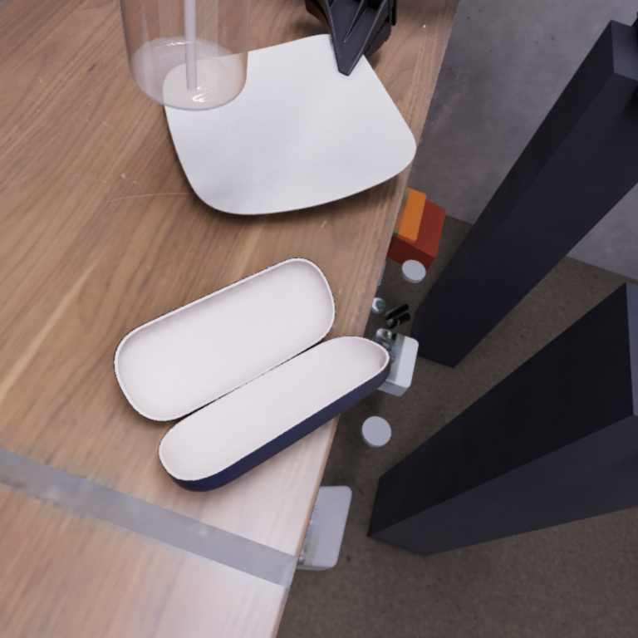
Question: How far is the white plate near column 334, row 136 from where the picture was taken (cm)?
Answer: The white plate near column 334, row 136 sits about 48.1 centimeters away.

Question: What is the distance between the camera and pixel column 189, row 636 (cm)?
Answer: Maybe 28.4 centimeters.

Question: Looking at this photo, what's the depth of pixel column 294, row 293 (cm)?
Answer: It's 38.6 centimeters away.

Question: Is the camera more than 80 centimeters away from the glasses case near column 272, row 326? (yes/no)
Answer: no

